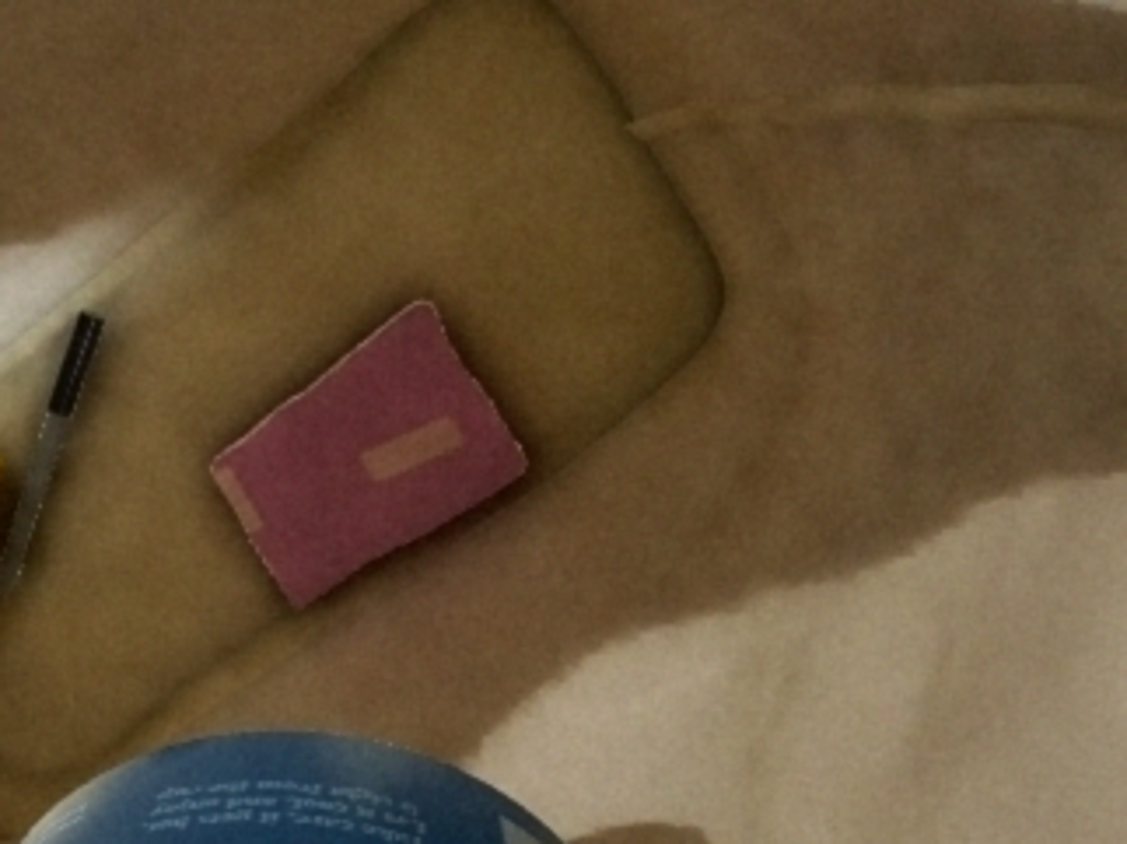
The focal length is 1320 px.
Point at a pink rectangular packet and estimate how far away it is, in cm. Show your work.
Pixel: (428, 446)
Opposite edges: (245, 527), (475, 384)
Size in pixels = √((475 - 245)² + (527 - 384)²) = 271 px
Actual size ≈ 7.7 cm
Depth = focal length × actual size / size in pixels = 1320 × 7.7 / 271 = 37.5 cm
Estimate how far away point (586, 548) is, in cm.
35.1
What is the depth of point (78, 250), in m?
0.329
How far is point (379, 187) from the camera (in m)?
0.360
